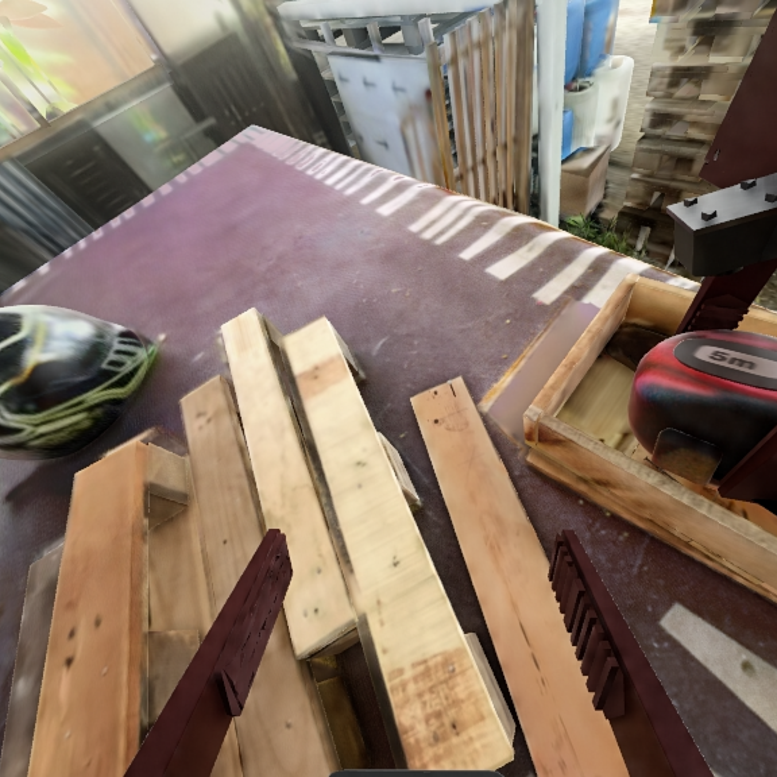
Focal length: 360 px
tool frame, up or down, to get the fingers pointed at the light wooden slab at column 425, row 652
Down.
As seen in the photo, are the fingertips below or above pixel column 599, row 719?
Above.
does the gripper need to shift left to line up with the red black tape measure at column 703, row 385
No.
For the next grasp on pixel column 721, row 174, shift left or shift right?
Right.
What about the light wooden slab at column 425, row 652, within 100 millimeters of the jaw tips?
No.
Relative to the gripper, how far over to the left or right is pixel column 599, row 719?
156 millimeters right.
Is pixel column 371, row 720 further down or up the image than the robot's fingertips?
Down.
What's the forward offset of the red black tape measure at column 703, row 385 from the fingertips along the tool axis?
41 millimeters.
